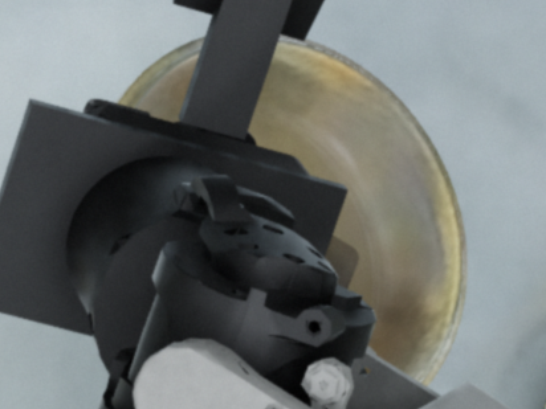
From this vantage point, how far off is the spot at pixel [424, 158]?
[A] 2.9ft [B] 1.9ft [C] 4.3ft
[C] 4.3ft
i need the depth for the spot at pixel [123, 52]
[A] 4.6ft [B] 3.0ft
[A] 4.6ft
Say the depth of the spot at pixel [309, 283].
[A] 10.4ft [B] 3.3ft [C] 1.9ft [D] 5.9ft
[B] 3.3ft
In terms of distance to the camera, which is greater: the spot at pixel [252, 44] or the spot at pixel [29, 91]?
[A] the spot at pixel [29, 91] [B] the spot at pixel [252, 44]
[A] the spot at pixel [29, 91]
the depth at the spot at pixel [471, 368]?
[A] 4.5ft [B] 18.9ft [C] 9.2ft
[A] 4.5ft
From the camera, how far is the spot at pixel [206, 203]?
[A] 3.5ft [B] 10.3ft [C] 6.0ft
[A] 3.5ft
